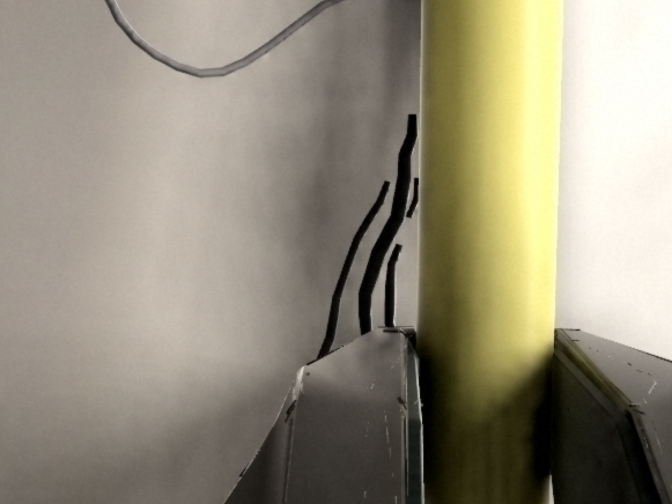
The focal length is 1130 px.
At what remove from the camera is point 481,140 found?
0.297ft

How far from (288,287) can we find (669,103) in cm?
4.5

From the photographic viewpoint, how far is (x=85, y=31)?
0.10 meters

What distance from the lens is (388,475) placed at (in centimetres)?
6.5

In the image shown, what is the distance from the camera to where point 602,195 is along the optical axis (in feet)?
0.38

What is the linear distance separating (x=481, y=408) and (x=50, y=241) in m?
0.04

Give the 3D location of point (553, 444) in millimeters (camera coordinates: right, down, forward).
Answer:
(18, 16, 94)

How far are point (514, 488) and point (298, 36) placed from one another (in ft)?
0.14

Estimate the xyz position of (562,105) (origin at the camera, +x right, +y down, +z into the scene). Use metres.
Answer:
(0.023, -0.015, 0.112)

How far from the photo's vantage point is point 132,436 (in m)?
0.10

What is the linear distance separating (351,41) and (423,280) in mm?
24

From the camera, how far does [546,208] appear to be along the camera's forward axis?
0.304 feet

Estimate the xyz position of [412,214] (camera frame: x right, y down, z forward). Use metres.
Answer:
(0.007, -0.004, 0.107)

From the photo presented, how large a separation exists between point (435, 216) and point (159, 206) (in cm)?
2.4

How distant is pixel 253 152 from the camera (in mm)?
101

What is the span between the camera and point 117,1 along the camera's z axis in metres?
0.10

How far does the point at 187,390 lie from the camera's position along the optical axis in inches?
4.06

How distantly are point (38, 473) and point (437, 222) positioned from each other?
0.135ft
